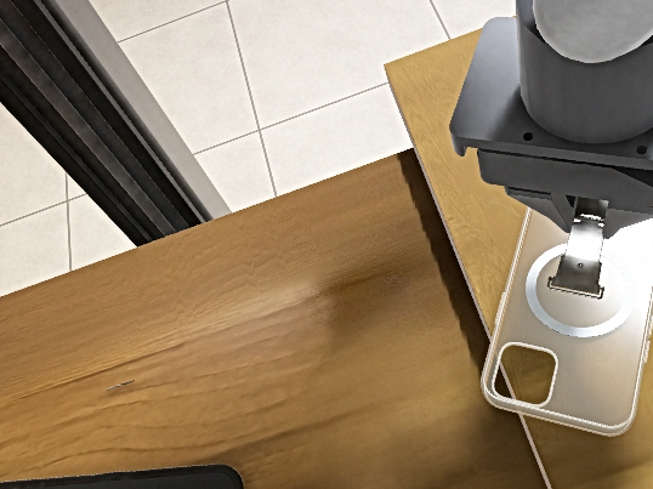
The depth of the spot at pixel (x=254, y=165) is 1547 millimeters.
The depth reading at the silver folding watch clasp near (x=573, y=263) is 352 millimeters.
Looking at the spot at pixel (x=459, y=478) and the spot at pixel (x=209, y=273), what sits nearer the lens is the spot at pixel (x=459, y=478).
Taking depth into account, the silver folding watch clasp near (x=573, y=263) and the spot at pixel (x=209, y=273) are 262 millimeters apart.
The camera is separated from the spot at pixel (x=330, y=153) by 1511 millimeters.
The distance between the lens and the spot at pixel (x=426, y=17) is 1636 millimeters.
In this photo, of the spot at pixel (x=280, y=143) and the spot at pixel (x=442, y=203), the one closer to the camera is the spot at pixel (x=442, y=203).
